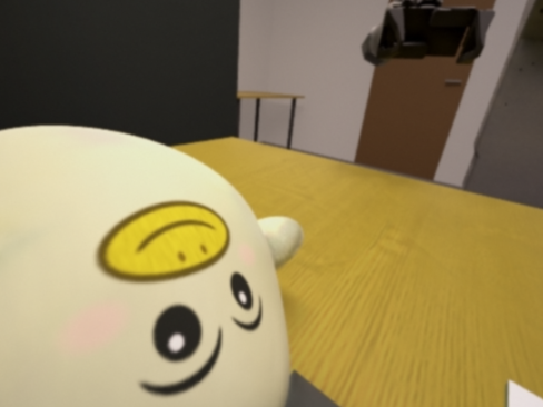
Q: is the white plush duck at (41, 268) more distant from the lens than the spot at pixel (145, 150)
A. Yes
B. No
A: B. No
Q: The spot at pixel (278, 260) is how far from the camera?
A. 16.7 inches
B. 6.1 inches
C. 10.1 inches
A: B. 6.1 inches
Q: Now find how far the white plush duck at (41, 268) is from the spot at pixel (252, 295).
A. 5.4 inches
B. 2.5 inches
C. 11.6 inches
A: B. 2.5 inches
Q: Find the depth of the spot at pixel (249, 383).
A. 3.0 inches
B. 1.5 inches
C. 0.8 inches
A: A. 3.0 inches
Q: Estimate depth: the spot at pixel (53, 228).
A. 2.7 inches
B. 4.8 inches
A: A. 2.7 inches
Q: depth check: the spot at pixel (263, 260) vs the spot at pixel (154, 226), which is farther
A. the spot at pixel (263, 260)
B. the spot at pixel (154, 226)
A: A. the spot at pixel (263, 260)
